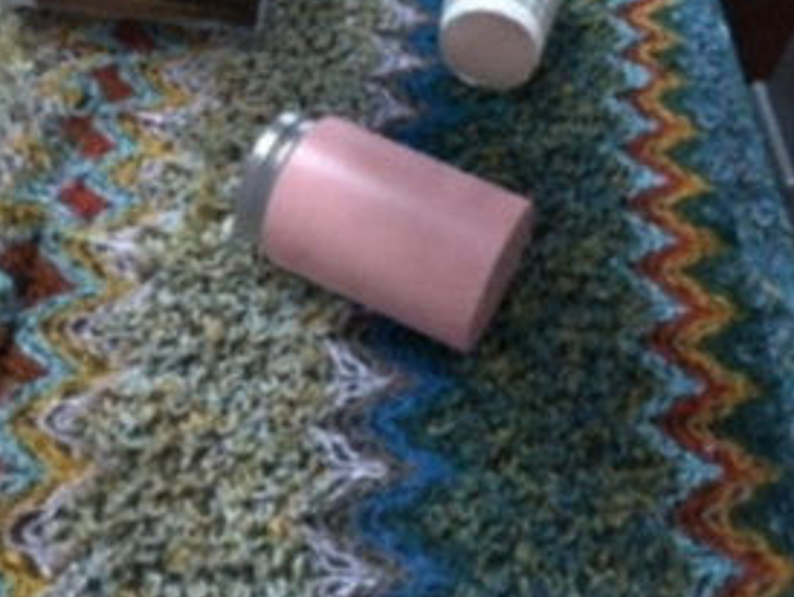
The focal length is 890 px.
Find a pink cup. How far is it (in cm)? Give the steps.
Pixel: (357, 184)
Edge pixels: (246, 161), (509, 282)
Size in the image = √((509 − 246)² + (282 − 161)²) = 289 px
Actual size ≈ 12.0 cm
Depth = focal length × actual size / size in the image = 890 × 12.0 / 289 = 37.0 cm
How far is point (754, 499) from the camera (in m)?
0.354
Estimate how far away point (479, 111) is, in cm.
47.4
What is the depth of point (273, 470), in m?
0.329
